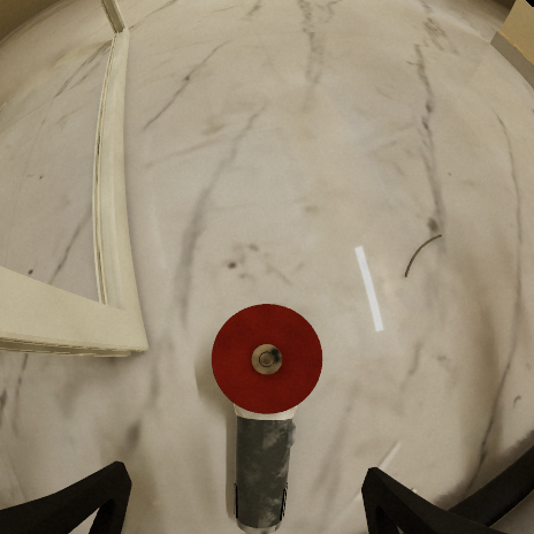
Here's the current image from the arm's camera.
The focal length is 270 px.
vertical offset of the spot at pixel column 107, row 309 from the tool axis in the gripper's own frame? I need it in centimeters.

up 1.6

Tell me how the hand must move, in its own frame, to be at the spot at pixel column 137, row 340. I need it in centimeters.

left 14.1 / down 3.3 / forward 21.8

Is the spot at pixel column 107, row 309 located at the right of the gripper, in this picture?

nope

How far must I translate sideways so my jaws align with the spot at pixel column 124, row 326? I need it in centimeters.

left 14.6

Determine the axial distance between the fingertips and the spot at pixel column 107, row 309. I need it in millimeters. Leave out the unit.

178

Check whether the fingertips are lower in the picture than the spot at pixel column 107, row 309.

yep

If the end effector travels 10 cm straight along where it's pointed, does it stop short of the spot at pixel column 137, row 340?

yep

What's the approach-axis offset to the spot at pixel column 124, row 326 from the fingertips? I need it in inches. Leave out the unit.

7.9

